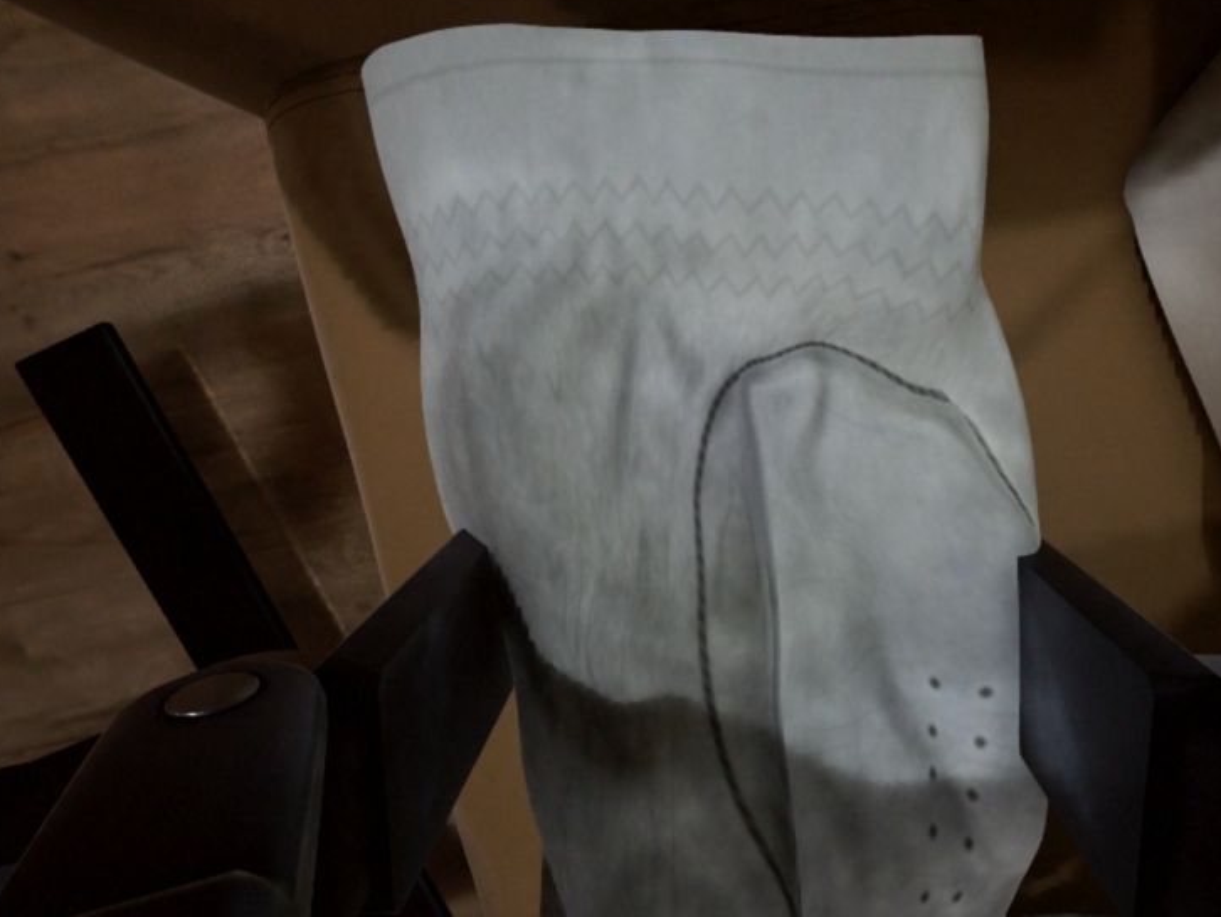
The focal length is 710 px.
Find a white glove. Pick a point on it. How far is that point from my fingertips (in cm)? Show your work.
Where the fingertips would meet: pixel (745, 586), depth ≈ 9.5 cm
White glove: pixel (752, 660), depth ≈ 7.4 cm
Ahead = object depth - fingertip depth = 7.4 - 9.5 = -2.1 cm
Right of the fingertips ≈ 0.0 cm
Down from the fingertips ≈ 0.3 cm
Distance = √(ahead² + right² + down²) = √((-2.1)² + 0.0² + 0.3²) = 2.1 cm
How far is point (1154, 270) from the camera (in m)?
0.21
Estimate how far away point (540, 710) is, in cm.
7.4
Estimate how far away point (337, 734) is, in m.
0.05
